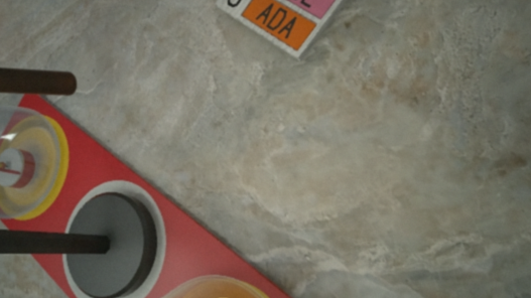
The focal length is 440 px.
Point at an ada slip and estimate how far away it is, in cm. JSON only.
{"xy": [285, 25], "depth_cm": 33.4}
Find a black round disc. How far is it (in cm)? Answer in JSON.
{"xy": [116, 243], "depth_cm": 35.1}
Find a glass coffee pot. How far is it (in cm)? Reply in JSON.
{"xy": [18, 166], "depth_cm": 36.9}
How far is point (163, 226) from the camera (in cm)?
35.1
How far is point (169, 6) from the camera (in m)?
0.397
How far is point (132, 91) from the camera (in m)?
0.398
